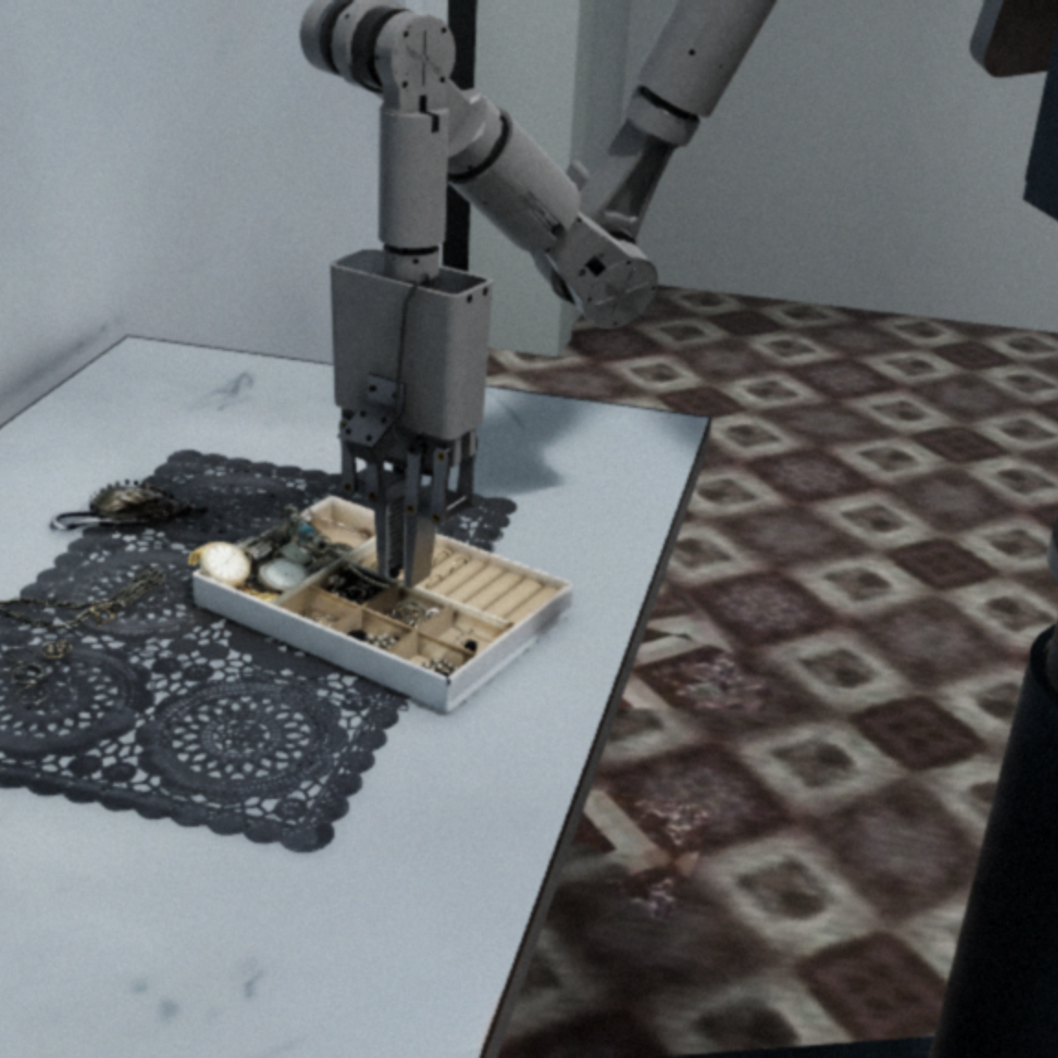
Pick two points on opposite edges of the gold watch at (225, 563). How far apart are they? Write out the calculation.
Physical size ≈ 4.1 cm
Opposite edges: (196, 549), (247, 574)
Apparent size = √((247 − 196)² + (574 − 549)²) = 57 px
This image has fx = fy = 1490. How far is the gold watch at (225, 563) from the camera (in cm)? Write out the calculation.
Distance from the camera = focal length × physical size ÷ apparent size = 1490 × 4.1 ÷ 57 = 107.2 cm
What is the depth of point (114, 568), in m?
1.097
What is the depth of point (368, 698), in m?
0.960
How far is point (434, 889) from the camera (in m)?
0.805
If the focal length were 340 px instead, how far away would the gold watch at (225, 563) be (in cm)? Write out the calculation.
Distance from the camera = focal length × physical size ÷ apparent size = 340 × 4.1 ÷ 57 = 24.5 cm
